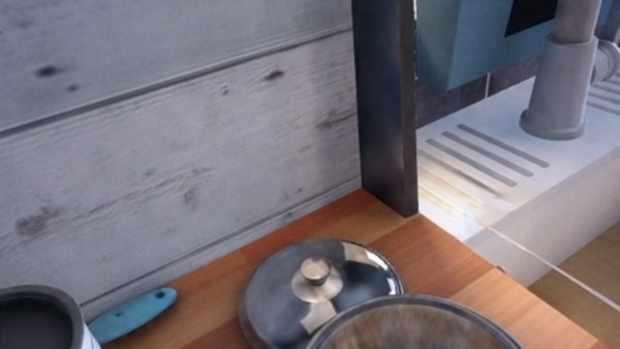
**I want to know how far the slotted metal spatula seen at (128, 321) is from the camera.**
23.4 cm

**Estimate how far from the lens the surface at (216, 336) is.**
23.5 cm

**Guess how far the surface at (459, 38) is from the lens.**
31.0 cm

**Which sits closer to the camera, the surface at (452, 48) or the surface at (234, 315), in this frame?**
the surface at (234, 315)

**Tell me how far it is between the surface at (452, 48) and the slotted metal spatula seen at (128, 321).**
26.7 cm

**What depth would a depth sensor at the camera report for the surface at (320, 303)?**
22.8 cm

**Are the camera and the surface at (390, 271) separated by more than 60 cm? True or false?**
false

